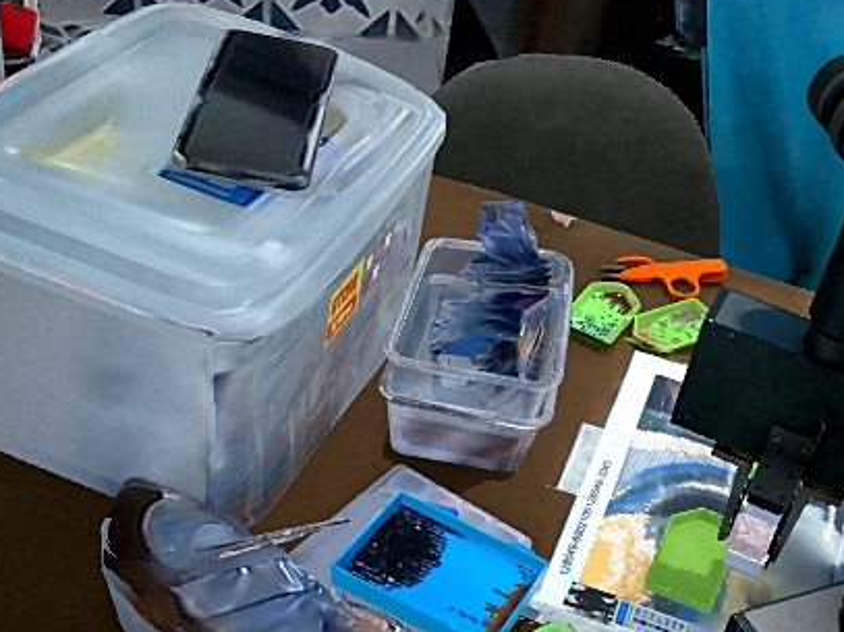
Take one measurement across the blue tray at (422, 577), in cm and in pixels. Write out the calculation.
Physical size ≈ 11.3 cm
Edge pixels: (362, 530), (521, 613)
Size in the image = √((521 − 362)² + (613 − 530)²) = 179 px
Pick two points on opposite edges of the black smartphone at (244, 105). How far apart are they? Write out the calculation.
Physical size ≈ 8.4 cm
Edge pixels: (195, 95), (325, 122)
Size in the image = √((325 − 195)² + (122 − 95)²) = 133 px
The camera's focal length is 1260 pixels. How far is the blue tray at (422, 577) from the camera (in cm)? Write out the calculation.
Depth = focal length × physical size / size in the image = 1260 × 11.3 / 179 = 79.5 cm
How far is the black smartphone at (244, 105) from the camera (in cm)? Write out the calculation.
Depth = focal length × physical size / size in the image = 1260 × 8.4 / 133 = 79.6 cm
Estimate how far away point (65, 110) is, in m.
0.781
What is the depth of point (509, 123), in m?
1.450
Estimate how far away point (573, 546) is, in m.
0.854
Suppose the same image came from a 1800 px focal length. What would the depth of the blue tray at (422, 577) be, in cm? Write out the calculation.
Depth = focal length × physical size / size in the image = 1800 × 11.3 / 179 = 113.6 cm
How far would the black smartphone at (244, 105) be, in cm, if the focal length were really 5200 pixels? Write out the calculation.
Depth = focal length × physical size / size in the image = 5200 × 8.4 / 133 = 328.4 cm
